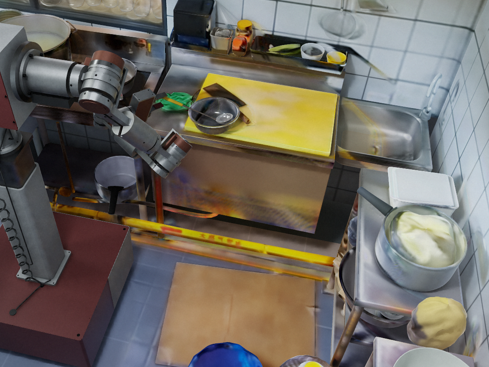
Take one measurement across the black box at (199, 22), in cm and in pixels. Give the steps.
True span ≈ 19.6 cm
Edge pixels: (173, 19), (215, 25)
Span in pixels = √((215 - 173)² + (25 - 19)²) = 42 px
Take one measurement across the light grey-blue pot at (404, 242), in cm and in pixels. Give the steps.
True span ≈ 27.7 cm
Edge pixels: (394, 282), (416, 203)
Span in pixels = √((416 - 394)² + (282 - 203)²) = 82 px
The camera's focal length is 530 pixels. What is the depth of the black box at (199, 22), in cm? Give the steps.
Distance from the camera = focal length · true span / span in pixels = 530 · 19.6 / 42 = 247.3 cm
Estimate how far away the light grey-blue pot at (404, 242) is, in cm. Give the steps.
Distance from the camera = focal length · true span / span in pixels = 530 · 27.7 / 82 = 179.0 cm
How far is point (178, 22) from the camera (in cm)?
232.9
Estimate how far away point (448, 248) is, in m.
1.62
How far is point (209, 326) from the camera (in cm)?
243.8
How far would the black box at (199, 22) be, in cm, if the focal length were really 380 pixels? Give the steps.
Distance from the camera = focal length · true span / span in pixels = 380 · 19.6 / 42 = 177.3 cm
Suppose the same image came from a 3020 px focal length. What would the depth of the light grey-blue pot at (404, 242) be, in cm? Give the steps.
Distance from the camera = focal length · true span / span in pixels = 3020 · 27.7 / 82 = 1020.2 cm
